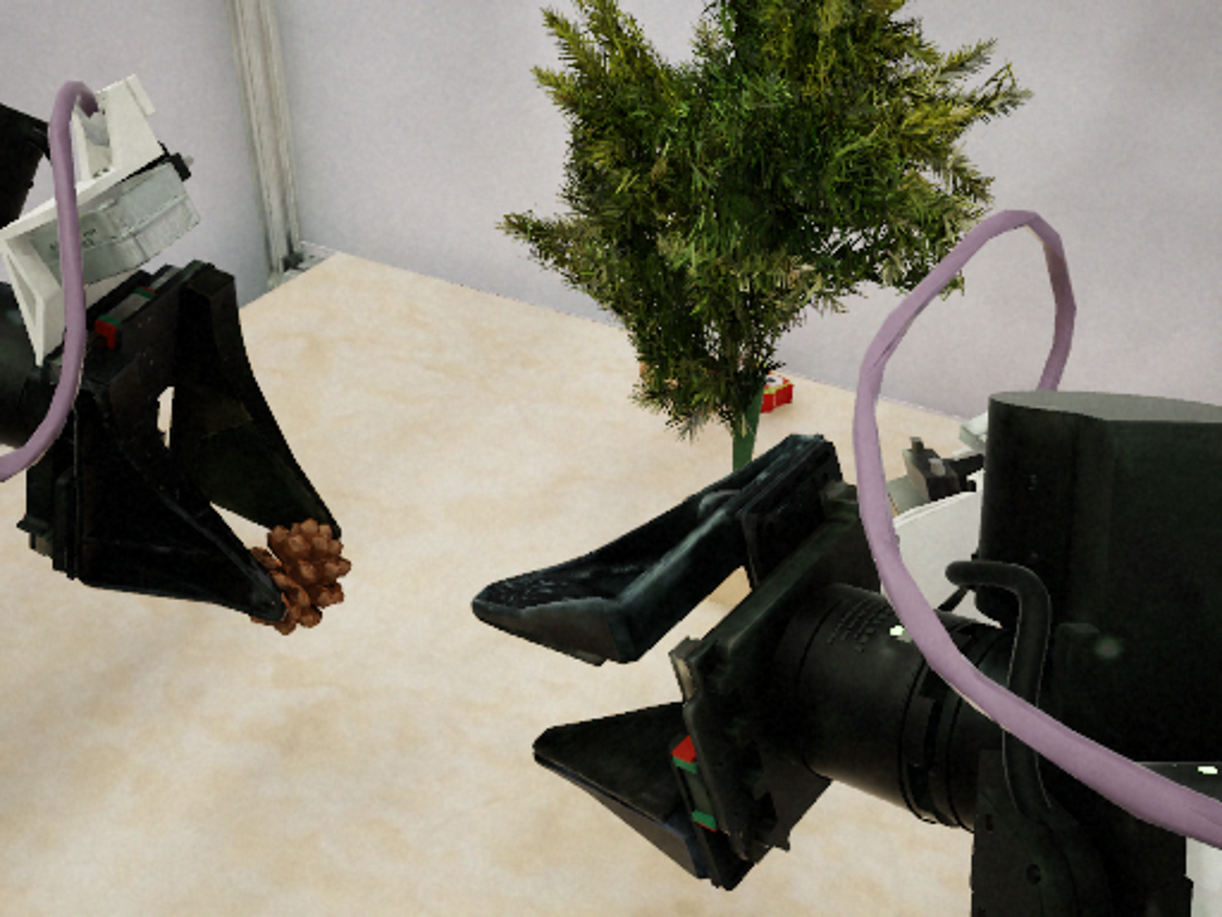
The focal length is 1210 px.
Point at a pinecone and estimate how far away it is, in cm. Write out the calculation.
Pixel: (306, 593)
Endpoints: (299, 523), (302, 625)
Span in pixels = √((302 - 299)² + (625 - 523)²) = 102 px
Physical span ≈ 4.2 cm
Depth = focal length × physical span / span in pixels = 1210 × 4.2 / 102 = 49.8 cm
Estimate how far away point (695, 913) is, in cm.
56.5
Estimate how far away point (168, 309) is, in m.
0.459
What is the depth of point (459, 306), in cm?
106.1
